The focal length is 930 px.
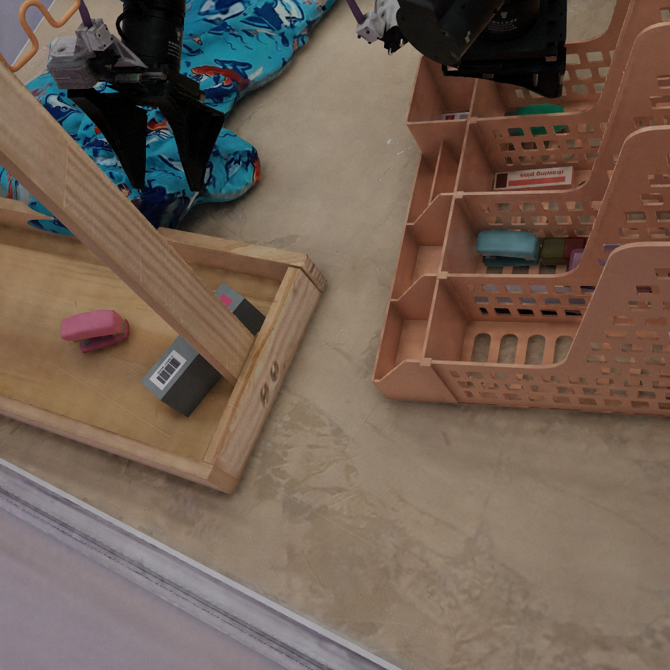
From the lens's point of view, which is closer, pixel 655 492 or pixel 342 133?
pixel 655 492

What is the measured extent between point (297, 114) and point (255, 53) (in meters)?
0.09

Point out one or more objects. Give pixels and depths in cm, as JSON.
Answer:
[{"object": "orange compartment basket", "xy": [441, 308], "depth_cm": 79.7}, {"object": "orange hanger", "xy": [24, 4], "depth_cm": 64.8}, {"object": "turquoise stapler", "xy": [525, 254], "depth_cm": 84.2}]

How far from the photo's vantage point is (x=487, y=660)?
2.402ft

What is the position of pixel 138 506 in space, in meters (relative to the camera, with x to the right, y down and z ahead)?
(-0.193, 0.168, 0.915)

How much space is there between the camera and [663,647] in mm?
690

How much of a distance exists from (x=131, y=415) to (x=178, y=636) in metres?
0.35

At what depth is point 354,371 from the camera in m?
0.89

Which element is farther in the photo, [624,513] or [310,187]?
[310,187]

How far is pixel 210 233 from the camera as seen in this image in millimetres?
1032

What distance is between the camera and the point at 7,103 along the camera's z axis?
58.6 centimetres

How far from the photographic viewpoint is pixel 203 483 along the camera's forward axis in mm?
883

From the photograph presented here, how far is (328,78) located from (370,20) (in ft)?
1.04

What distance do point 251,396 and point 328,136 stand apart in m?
0.33

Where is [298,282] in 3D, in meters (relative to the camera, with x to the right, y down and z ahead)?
(-0.035, -0.050, 0.898)

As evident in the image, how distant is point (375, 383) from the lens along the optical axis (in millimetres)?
831

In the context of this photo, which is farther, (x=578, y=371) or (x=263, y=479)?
(x=263, y=479)

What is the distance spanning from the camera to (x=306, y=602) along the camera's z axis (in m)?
0.81
